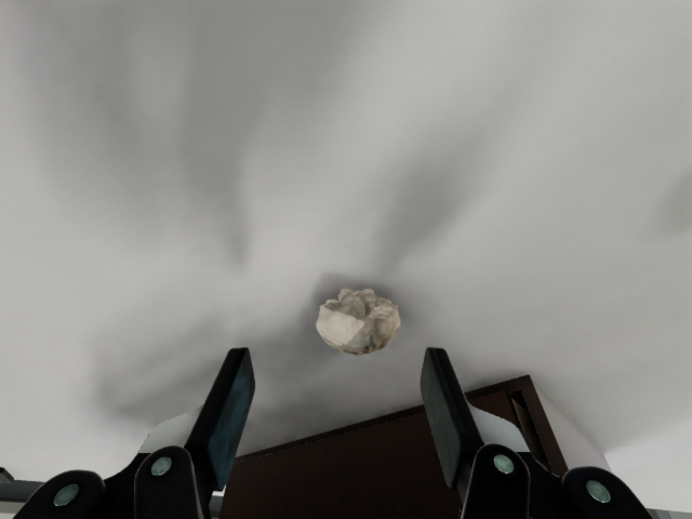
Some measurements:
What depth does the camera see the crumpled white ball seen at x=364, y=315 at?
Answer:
15.2 cm.
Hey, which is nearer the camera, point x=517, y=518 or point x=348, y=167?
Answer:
Point x=517, y=518.
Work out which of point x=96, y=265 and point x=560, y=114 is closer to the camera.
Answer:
Point x=560, y=114.
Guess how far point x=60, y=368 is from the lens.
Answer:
22.9 cm.
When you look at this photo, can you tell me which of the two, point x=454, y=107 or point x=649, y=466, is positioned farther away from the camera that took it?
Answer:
Point x=649, y=466.
